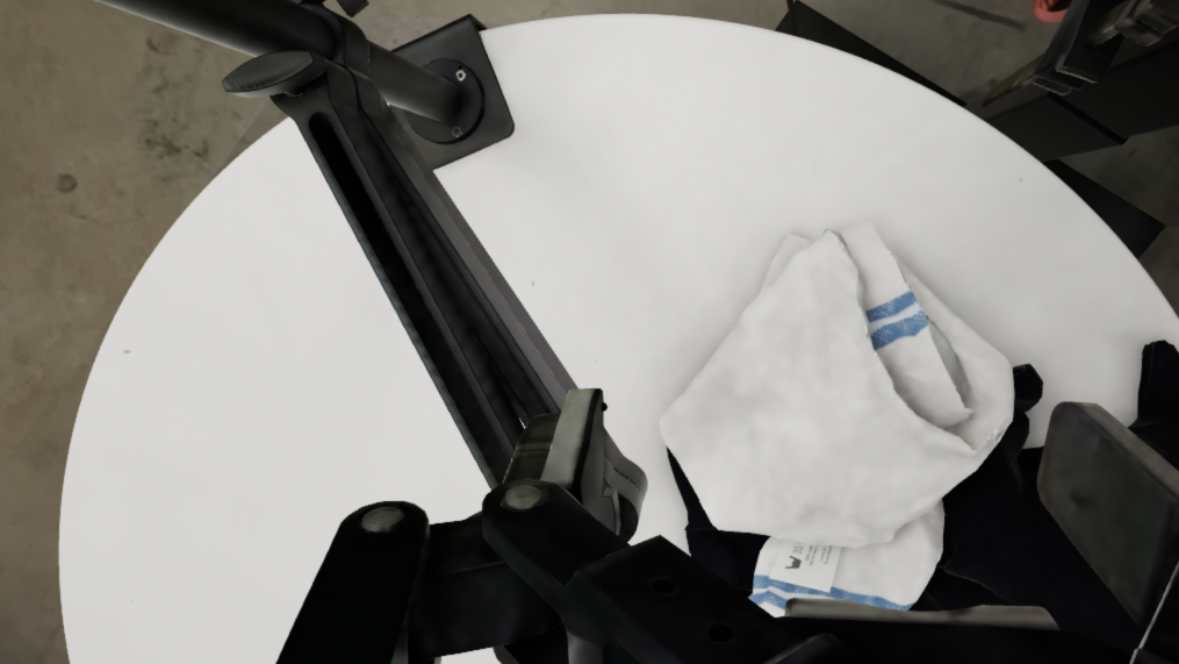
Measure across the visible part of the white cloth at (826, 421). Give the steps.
Actual size ≈ 16.4 cm
Edges: (719, 347), (943, 502)
Size in pixels = √((943 - 719)² + (502 - 347)²) = 272 px
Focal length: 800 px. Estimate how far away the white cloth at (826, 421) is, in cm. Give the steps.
Distance from the camera = focal length · actual size / size in pixels = 800 · 16.4 / 272 = 48.2 cm
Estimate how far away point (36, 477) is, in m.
1.454
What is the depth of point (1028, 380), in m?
0.492
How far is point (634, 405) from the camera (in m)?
0.569
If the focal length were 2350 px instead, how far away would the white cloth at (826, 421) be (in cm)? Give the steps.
Distance from the camera = focal length · actual size / size in pixels = 2350 · 16.4 / 272 = 141.7 cm
